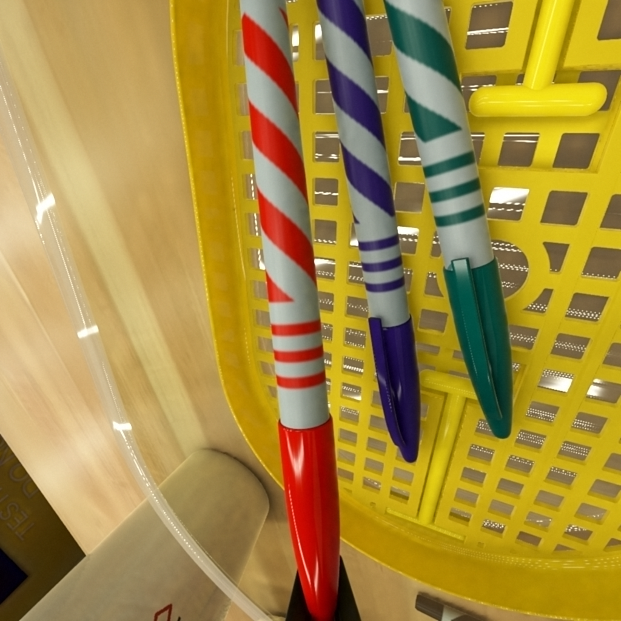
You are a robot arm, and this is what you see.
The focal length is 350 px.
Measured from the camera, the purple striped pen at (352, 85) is 7 cm away.
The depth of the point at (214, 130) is 9 cm.
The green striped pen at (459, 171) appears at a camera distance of 7 cm.
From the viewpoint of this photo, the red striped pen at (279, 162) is 6 cm away.
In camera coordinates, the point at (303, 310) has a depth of 7 cm.
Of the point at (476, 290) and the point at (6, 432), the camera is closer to the point at (476, 290).
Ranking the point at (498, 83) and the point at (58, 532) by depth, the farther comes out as the point at (58, 532).
